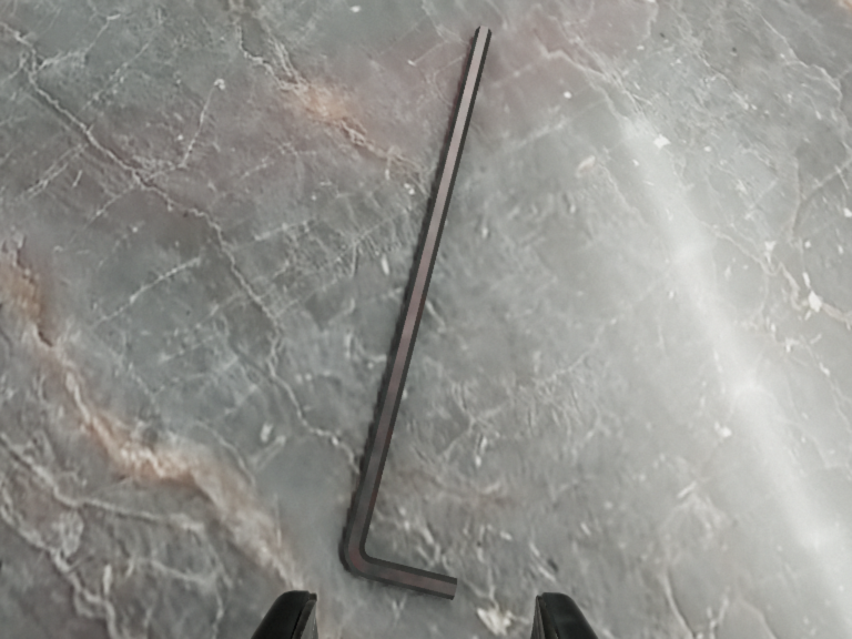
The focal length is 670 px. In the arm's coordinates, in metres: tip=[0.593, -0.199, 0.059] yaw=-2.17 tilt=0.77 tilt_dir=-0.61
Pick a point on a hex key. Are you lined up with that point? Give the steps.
Hex key: at (387, 424)
Where the gripper would land, going straight down: (409, 578)
Gap right in the picture ~ -0.007 m
Gap up in the picture ~ 0.038 m
Picture right, in the arm's axes = (cos(yaw), sin(yaw)) = (cos(-2.17), sin(-2.17)) = (-0.564, -0.826)
Picture up, in the arm's axes = (-sin(yaw), cos(yaw)) = (0.826, -0.564)
Move = gap right * picture right + gap up * picture up = -0.007 * (-0.564, -0.826) + 0.038 * (0.826, -0.564) = (0.035, -0.016) m
Target = tip + move = (0.593, -0.199) + (0.035, -0.016) = (0.628, -0.215) m
Distance to move = sqrt(0.035**2 + (-0.016)**2) = 0.038 m
Lined up (within 0.02 m)? 0.038 >= 0.02, so no
